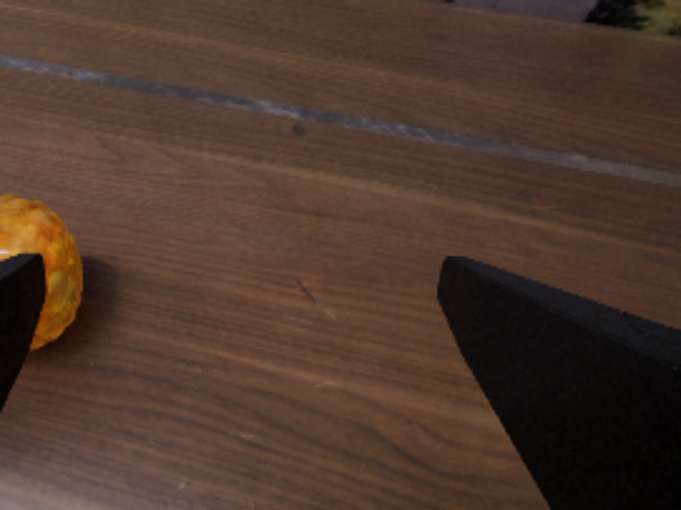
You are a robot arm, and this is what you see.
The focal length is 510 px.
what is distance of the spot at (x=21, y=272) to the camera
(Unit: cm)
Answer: Approximately 8.3 cm.
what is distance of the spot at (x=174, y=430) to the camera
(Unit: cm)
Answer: Approximately 30.1 cm.
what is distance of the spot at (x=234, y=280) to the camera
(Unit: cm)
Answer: Approximately 36.7 cm.
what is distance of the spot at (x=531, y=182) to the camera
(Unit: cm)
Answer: Approximately 49.1 cm.
